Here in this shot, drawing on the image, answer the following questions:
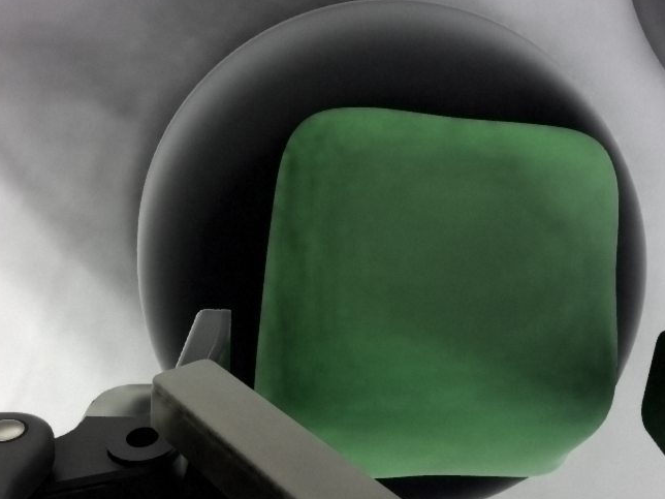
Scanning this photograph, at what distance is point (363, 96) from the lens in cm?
20.2

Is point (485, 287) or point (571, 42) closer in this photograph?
point (485, 287)

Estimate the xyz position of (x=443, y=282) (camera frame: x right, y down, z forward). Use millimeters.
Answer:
(23, 7, 166)

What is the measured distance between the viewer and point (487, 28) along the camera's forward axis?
0.770 feet

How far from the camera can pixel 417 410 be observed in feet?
0.523

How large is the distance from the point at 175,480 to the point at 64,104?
176 millimetres

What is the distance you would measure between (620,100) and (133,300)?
179mm

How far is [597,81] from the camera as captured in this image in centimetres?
25.9

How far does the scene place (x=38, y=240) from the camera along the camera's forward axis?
0.893 ft

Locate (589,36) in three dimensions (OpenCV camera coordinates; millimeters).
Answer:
(82, -68, 254)

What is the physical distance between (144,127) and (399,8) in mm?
90

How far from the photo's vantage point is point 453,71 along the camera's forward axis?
206mm

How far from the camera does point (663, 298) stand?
0.285 meters

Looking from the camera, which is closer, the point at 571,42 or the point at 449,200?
the point at 449,200

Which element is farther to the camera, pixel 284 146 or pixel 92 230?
pixel 92 230

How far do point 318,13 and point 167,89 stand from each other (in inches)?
2.14

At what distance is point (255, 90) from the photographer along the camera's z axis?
215 millimetres

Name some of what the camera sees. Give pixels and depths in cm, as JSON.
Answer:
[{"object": "green rounded square block", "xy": [417, 262], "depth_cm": 16.7}]
